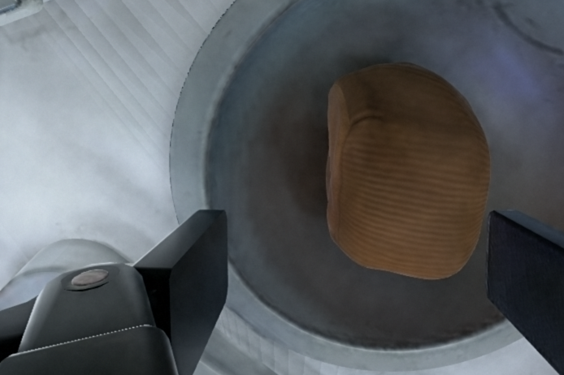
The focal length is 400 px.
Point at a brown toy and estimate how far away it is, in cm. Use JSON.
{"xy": [433, 145], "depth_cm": 13.0}
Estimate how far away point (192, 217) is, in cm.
8.6
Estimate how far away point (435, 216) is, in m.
0.130
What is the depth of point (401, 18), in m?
0.163
